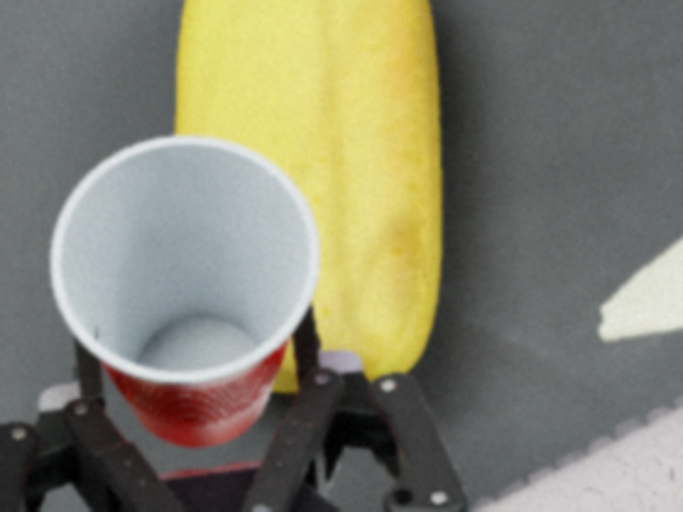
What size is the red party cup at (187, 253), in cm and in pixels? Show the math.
Physical size ≈ 8.0 cm
Edges: (124, 396), (236, 144)
Size in pixels = √((236 − 124)² + (396 − 144)²) = 276 px
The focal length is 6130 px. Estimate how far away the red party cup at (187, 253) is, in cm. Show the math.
Distance = focal length × physical size ÷ size in pixels = 6130 × 8.0 ÷ 276 = 177.7 cm
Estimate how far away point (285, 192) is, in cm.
175.2
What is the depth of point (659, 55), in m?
1.99
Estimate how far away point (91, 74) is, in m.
1.99
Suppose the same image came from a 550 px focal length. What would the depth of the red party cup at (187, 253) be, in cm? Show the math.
Distance = focal length × physical size ÷ size in pixels = 550 × 8.0 ÷ 276 = 15.9 cm
